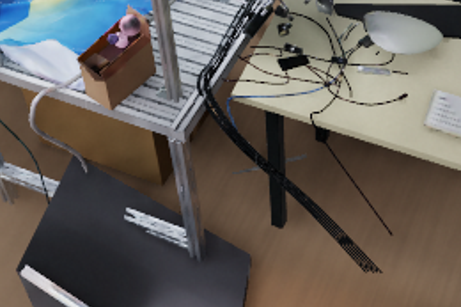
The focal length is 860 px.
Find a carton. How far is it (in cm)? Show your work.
Location: (116, 77)
Edges: (87, 95), (150, 29)
Apparent size = √((150 - 87)² + (95 - 29)²) = 91 px
Actual size ≈ 23.4 cm
Depth = focal length × actual size / apparent size = 860 × 23.4 / 91 = 221.1 cm
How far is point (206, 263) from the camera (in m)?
2.60
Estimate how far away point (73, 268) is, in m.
2.47
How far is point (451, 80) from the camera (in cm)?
226.1
